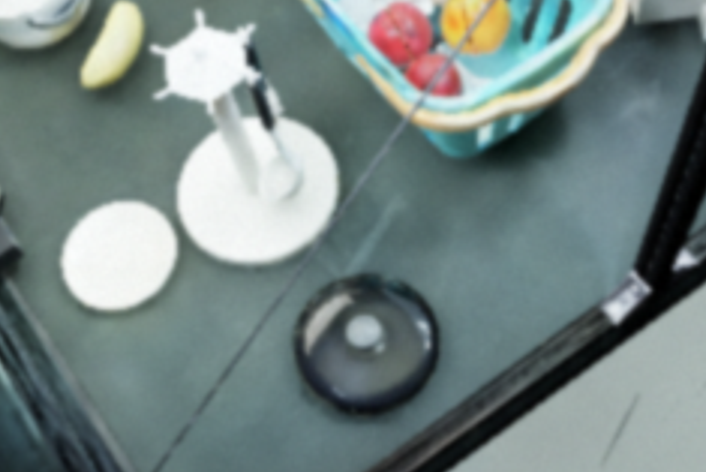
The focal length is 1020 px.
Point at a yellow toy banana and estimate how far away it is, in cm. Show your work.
Position in the image: (106, 61)
Opposite edges: (95, 89), (137, 6)
Span in the image = sqrt((137 - 95)^2 + (89 - 6)^2) = 93 px
True span ≈ 8.7 cm
Distance from the camera = focal length * true span / span in the image = 1020 * 8.7 / 93 = 95.4 cm
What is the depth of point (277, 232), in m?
0.843
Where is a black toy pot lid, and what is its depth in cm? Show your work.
Position in the image: (356, 341)
Opposite edges: (292, 344), (441, 344)
Span in the image = 441 - 292 = 149 px
True span ≈ 11.7 cm
Distance from the camera = focal length * true span / span in the image = 1020 * 11.7 / 149 = 80.1 cm
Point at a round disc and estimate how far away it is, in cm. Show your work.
Position in the image: (145, 245)
Opposite edges: (63, 255), (173, 255)
Span in the image = 173 - 63 = 110 px
True span ≈ 9.7 cm
Distance from the camera = focal length * true span / span in the image = 1020 * 9.7 / 110 = 89.9 cm
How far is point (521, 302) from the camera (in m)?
0.799
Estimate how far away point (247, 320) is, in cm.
83.4
